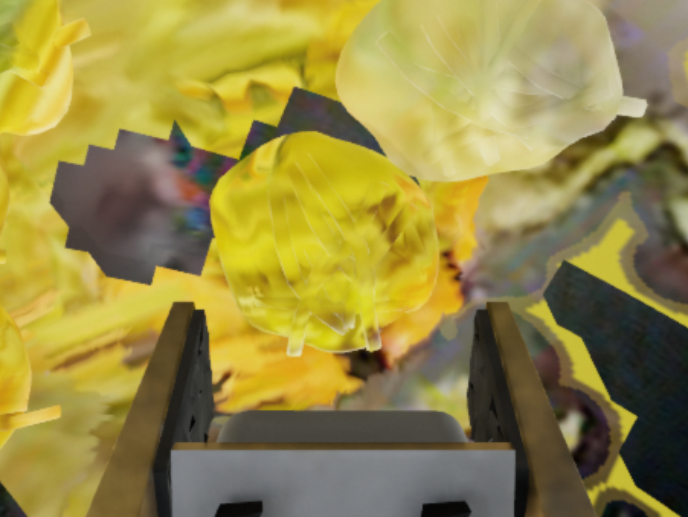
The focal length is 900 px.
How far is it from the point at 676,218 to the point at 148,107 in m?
0.119

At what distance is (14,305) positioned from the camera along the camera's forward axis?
0.691 feet

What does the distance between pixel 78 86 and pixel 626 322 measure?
13.7cm

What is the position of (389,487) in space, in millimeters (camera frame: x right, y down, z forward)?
(4, 18, 70)

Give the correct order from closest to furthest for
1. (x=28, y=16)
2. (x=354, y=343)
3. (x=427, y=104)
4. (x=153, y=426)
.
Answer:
(x=153, y=426) < (x=28, y=16) < (x=427, y=104) < (x=354, y=343)

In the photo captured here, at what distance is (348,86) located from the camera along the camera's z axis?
0.186m

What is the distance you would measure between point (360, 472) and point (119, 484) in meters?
0.067

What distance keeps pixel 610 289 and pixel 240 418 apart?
5.90 inches

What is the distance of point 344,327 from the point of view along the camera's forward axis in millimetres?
208

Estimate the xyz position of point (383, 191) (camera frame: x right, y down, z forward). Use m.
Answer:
(0.008, -0.014, 0.190)

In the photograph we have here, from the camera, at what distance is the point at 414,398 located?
0.234m

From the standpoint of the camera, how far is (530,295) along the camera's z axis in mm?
221

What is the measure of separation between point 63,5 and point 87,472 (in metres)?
0.119

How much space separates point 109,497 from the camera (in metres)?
0.124

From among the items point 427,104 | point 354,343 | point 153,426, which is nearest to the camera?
point 153,426

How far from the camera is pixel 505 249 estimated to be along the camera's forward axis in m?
0.215

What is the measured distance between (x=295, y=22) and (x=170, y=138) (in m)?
0.041

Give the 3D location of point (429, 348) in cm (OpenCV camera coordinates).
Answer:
(2.2, 2.3, 23.0)

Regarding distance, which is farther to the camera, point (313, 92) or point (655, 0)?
point (313, 92)

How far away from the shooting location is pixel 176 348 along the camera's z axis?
0.155 m

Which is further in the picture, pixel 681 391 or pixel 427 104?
pixel 681 391

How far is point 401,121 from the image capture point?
0.190 metres
